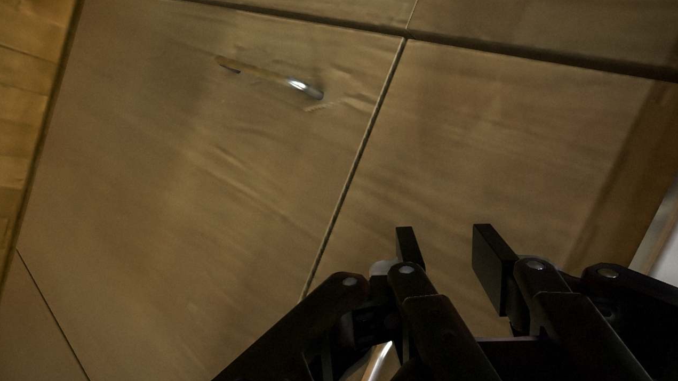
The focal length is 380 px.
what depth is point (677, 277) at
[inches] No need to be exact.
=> Around 5 inches.
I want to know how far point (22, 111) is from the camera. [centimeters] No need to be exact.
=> The camera is 64 centimeters from point (22, 111).
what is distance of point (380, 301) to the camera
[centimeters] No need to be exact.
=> About 12 centimeters from the camera.
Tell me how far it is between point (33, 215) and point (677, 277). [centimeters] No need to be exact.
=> Just about 75 centimeters.
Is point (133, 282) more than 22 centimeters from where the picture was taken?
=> Yes
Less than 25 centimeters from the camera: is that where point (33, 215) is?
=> No
